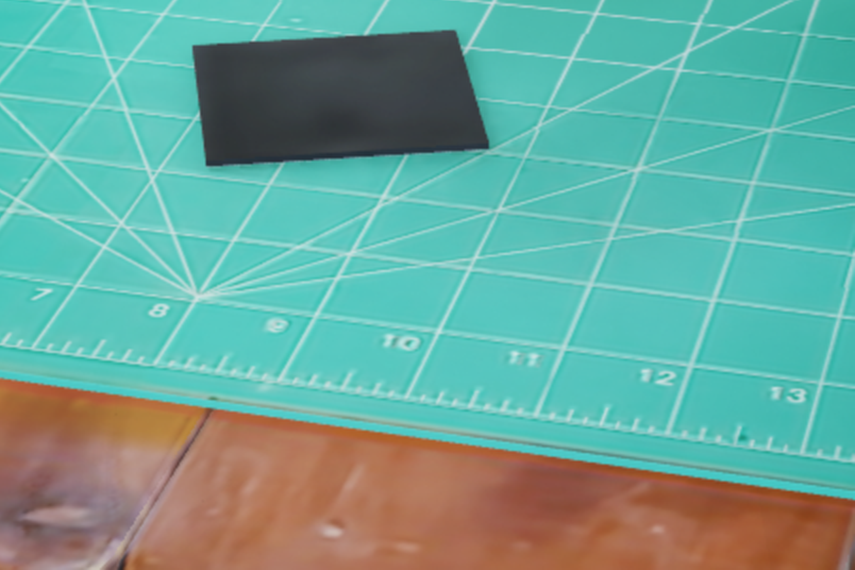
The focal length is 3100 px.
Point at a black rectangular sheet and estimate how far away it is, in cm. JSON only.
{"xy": [440, 114], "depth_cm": 69.6}
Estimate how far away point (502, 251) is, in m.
0.646
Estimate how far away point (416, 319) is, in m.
0.622
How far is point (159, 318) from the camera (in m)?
0.624
